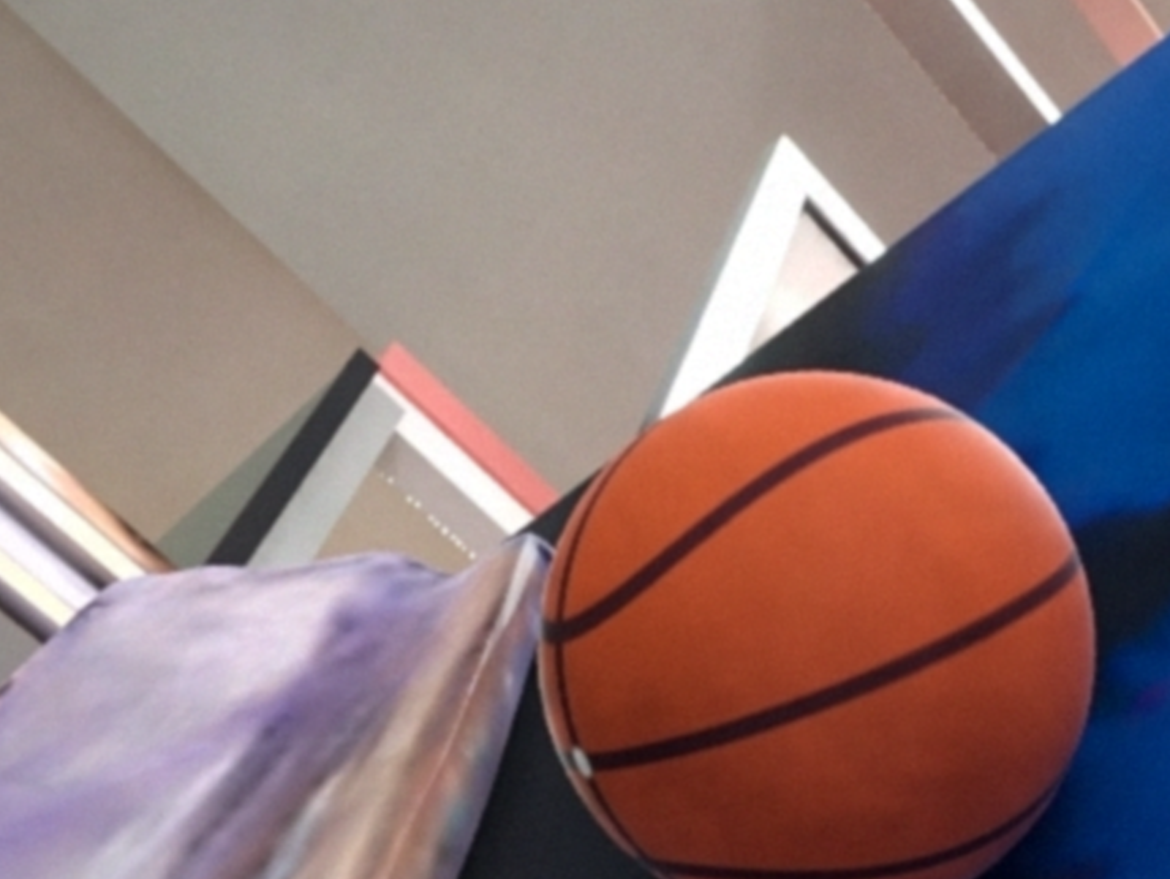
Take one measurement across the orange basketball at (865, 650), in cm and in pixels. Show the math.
Real size ≈ 5.6 cm
Edge pixels: (538, 650), (1093, 650)
Size in pixels = 1093 - 538 = 555 px
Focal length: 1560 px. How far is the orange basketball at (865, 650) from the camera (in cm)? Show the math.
Distance = focal length × real size / size in pixels = 1560 × 5.6 / 555 = 15.7 cm
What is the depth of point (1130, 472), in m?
0.21
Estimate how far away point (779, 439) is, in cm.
15.4
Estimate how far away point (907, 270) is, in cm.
34.1
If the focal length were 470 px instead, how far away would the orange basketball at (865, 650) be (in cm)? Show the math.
Distance = focal length × real size / size in pixels = 470 × 5.6 / 555 = 4.7 cm
